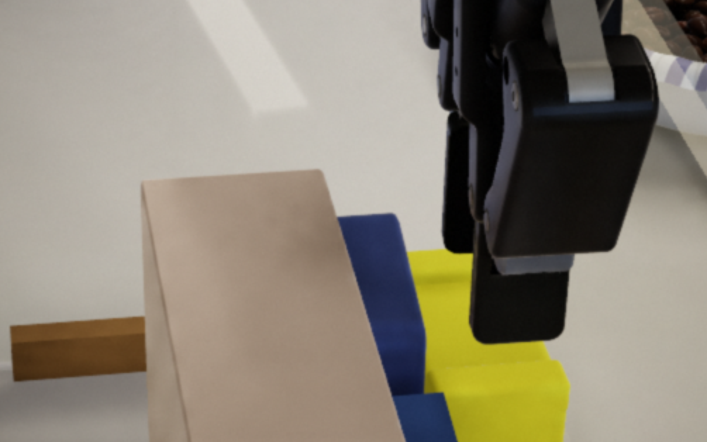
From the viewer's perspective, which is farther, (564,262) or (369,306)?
(369,306)

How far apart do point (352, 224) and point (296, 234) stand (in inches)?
1.89

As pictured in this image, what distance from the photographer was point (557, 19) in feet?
1.464

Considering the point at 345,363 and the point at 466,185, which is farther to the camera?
the point at 466,185

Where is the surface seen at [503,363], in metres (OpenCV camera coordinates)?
(0.038, 0.036, 0.568)

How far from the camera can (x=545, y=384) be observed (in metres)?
0.561

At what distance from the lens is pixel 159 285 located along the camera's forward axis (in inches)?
20.07

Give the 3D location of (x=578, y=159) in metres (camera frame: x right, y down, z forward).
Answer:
(0.045, -0.012, 0.448)

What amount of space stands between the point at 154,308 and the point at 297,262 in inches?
1.43

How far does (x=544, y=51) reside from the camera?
44.4cm

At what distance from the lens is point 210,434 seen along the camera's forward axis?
0.467m

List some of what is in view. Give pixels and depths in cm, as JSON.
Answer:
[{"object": "brown bar", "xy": [89, 338], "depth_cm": 60.3}]

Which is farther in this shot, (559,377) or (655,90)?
(559,377)

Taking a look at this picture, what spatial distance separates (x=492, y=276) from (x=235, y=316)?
0.060 m

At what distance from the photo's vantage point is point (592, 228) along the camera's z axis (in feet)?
1.550

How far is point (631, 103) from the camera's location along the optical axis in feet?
1.432

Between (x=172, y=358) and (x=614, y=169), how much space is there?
106 millimetres

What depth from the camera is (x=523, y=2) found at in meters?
0.452
